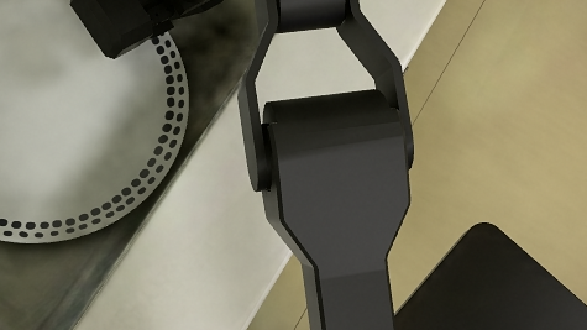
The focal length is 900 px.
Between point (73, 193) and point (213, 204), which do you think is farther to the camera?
point (73, 193)

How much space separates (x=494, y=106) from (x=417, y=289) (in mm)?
1009

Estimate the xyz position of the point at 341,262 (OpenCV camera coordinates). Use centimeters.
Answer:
(2.4, 4.9, 45.7)

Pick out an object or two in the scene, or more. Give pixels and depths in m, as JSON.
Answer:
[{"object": "white patterned plate", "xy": [57, 151], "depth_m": 0.793}]

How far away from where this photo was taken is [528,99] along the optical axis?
1.669 metres

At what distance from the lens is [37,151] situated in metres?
0.790

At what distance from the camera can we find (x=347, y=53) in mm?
706

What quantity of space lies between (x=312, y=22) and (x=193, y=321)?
249 millimetres

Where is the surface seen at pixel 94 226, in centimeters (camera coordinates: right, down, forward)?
(-16.9, 5.2, 75.9)

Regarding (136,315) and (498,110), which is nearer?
(136,315)

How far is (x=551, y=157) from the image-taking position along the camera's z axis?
163.9 cm

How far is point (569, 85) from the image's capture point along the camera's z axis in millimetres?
1690

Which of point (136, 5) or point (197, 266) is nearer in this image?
point (197, 266)

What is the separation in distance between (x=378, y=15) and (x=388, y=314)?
0.325 metres

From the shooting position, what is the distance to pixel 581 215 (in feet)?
5.287

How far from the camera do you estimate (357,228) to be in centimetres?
45.6

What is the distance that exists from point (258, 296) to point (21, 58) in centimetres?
34.4

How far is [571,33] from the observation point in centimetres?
172.6
